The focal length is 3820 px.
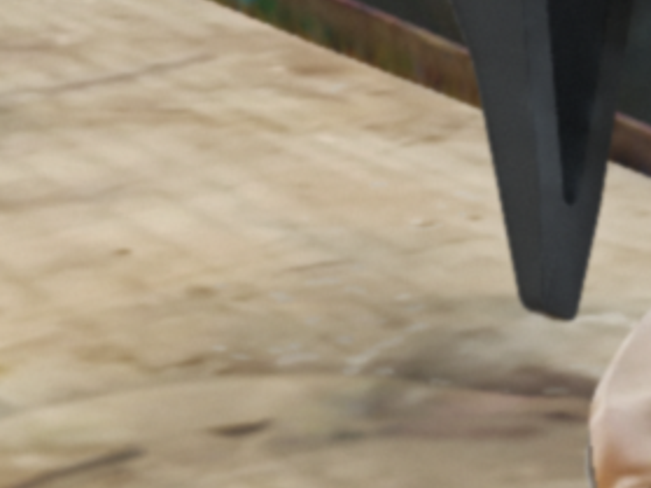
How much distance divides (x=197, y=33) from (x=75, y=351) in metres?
0.189

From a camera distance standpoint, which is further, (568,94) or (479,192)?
(479,192)

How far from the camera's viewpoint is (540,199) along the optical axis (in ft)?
1.614

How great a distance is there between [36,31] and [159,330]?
19.4 centimetres

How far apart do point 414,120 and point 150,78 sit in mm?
67

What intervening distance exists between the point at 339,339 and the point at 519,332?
3.0 centimetres

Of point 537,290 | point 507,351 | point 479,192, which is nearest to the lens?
point 537,290

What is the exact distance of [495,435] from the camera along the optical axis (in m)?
0.590

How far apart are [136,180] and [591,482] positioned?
0.274 m

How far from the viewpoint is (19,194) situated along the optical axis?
718 millimetres

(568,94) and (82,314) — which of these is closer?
(568,94)

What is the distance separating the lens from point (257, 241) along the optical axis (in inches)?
26.93

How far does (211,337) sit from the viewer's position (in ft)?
2.097

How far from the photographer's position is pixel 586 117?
51.1cm

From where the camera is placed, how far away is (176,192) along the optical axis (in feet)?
2.341

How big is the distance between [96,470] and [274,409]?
0.034 metres

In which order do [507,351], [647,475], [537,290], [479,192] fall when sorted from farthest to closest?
[479,192] → [507,351] → [537,290] → [647,475]

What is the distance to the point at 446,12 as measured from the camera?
6.777ft

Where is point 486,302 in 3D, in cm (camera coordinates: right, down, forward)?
(2.7, 1.0, 64.6)

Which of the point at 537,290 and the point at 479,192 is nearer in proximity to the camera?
the point at 537,290

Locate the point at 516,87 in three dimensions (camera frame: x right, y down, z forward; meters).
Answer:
(0.025, -0.020, 0.489)

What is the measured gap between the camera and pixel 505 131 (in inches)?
19.33

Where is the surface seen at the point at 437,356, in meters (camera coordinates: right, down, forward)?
(0.018, 0.018, 0.624)
